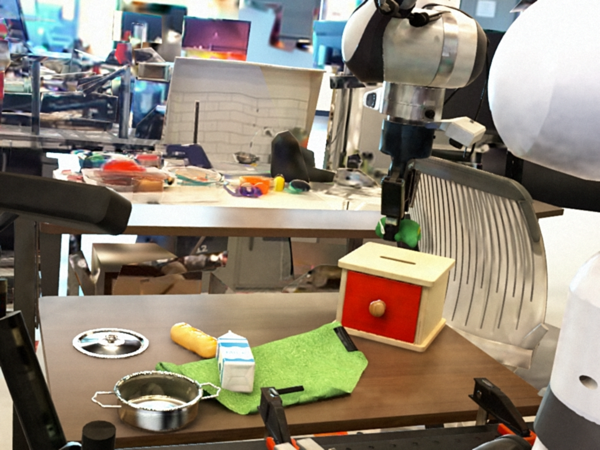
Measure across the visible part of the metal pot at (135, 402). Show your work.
Physical span ≈ 11.4 cm
Opposite edges: (92, 401), (198, 401)
Span in pixels = 198 − 92 = 106 px
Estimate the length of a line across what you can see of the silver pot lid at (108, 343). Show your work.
Physical span ≈ 9.9 cm
Opposite edges: (72, 343), (148, 343)
Span in pixels = 148 − 72 = 76 px
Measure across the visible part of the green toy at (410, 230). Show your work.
Physical span ≈ 3.5 cm
Opposite edges: (405, 243), (414, 221)
Span in pixels = √((414 − 405)² + (243 − 221)²) = 24 px
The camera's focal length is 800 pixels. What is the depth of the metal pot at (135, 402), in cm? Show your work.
Distance = focal length × physical span ÷ span in pixels = 800 × 11.4 ÷ 106 = 86.0 cm
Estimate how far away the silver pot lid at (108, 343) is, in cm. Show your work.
Distance = focal length × physical span ÷ span in pixels = 800 × 9.9 ÷ 76 = 104.2 cm
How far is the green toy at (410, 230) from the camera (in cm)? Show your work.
Distance = focal length × physical span ÷ span in pixels = 800 × 3.5 ÷ 24 = 116.7 cm
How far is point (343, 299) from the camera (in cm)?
120.9
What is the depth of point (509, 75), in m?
0.450
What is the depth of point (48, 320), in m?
1.134
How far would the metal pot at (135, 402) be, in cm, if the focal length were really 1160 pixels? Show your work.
Distance = focal length × physical span ÷ span in pixels = 1160 × 11.4 ÷ 106 = 124.8 cm
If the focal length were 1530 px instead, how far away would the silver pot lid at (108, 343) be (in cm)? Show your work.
Distance = focal length × physical span ÷ span in pixels = 1530 × 9.9 ÷ 76 = 199.3 cm
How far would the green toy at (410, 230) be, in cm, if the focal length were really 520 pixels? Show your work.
Distance = focal length × physical span ÷ span in pixels = 520 × 3.5 ÷ 24 = 75.8 cm
